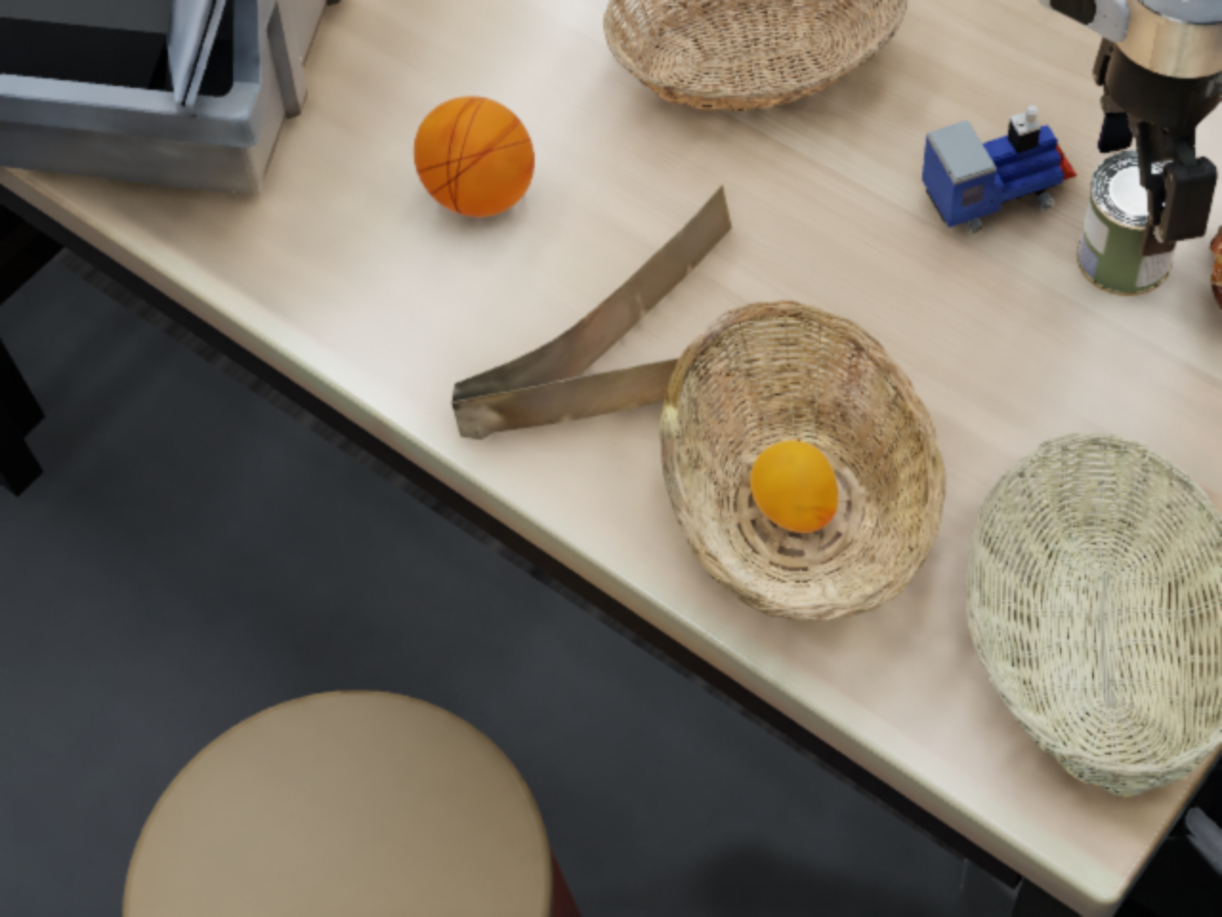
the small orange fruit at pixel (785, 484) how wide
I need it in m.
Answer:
around 0.06m
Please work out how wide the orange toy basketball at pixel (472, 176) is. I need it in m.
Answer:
around 0.09m
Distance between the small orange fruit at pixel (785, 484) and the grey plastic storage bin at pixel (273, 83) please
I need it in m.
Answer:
around 0.52m
